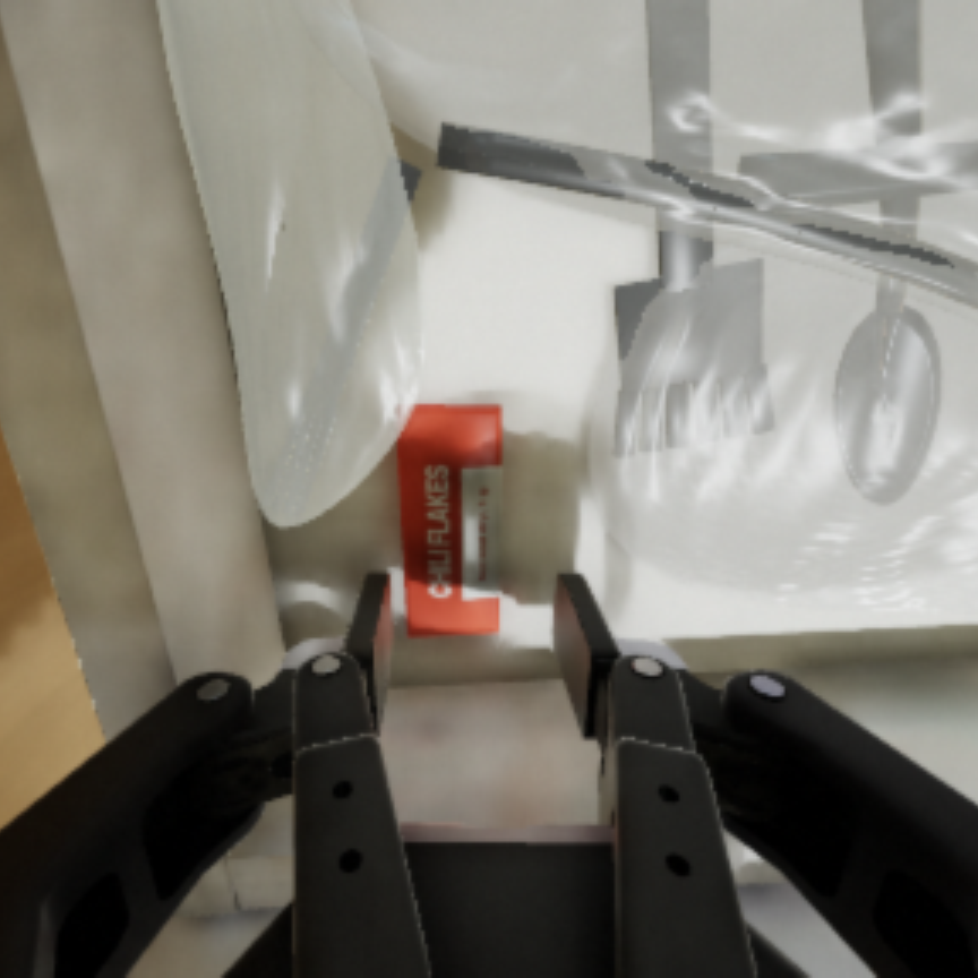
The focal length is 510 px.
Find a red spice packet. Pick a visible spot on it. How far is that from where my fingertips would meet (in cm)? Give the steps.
Where the fingertips would meet: at (473, 603), depth ≈ 14.0 cm
Red spice packet: at (456, 602), depth ≈ 14.6 cm
Ahead = object depth − fingertip depth = 14.6 − 14.0 = 0.6 cm
Right of the fingertips ≈ -0.4 cm
Down from the fingertips ≈ 0.2 cm
Distance = √(ahead² + right² + down²) = √(0.6² + (-0.4)² + 0.2²) = 0.7 cm
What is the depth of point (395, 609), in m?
0.15
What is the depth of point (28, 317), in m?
0.07
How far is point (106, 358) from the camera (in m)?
0.08
